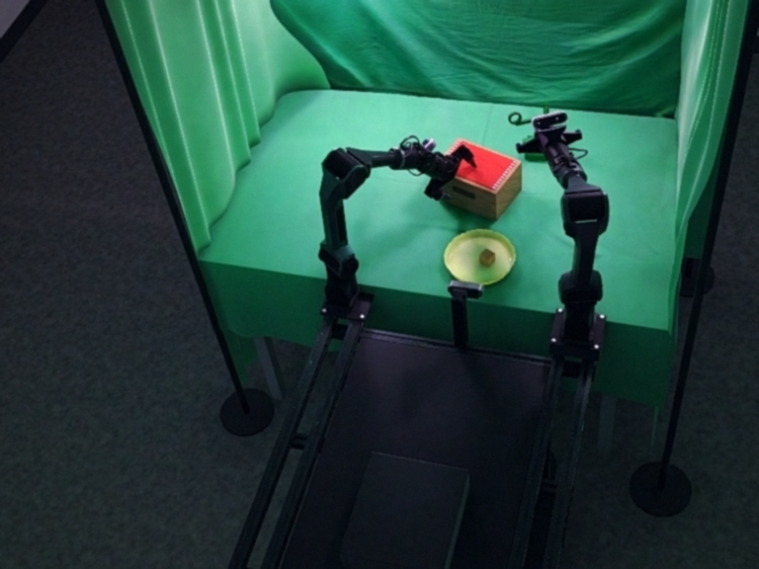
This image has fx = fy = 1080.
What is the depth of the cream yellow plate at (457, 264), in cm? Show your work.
Actual span ~ 18.3 cm
Opposite edges: (444, 257), (514, 257)
Span in the image = 514 - 444 = 70 px
Depth = focal length * actual span / span in the image = 1080 * 18.3 / 70 = 282.3 cm
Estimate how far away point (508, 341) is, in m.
2.827
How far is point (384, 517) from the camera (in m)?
2.378
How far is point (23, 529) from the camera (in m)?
3.314
